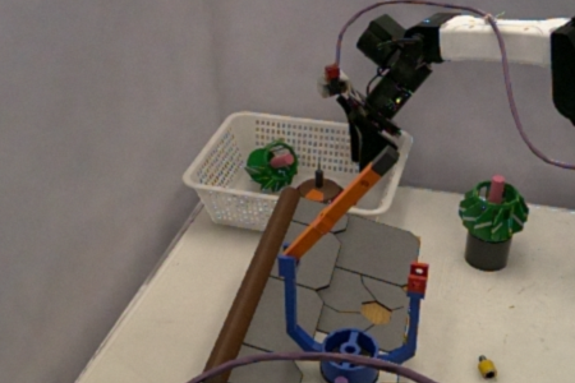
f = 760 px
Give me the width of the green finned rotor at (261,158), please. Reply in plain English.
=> Close to 9.4 centimetres.
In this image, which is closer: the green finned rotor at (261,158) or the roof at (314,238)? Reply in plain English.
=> Closer: the roof
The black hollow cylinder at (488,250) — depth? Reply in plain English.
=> Approximately 118.8 centimetres.
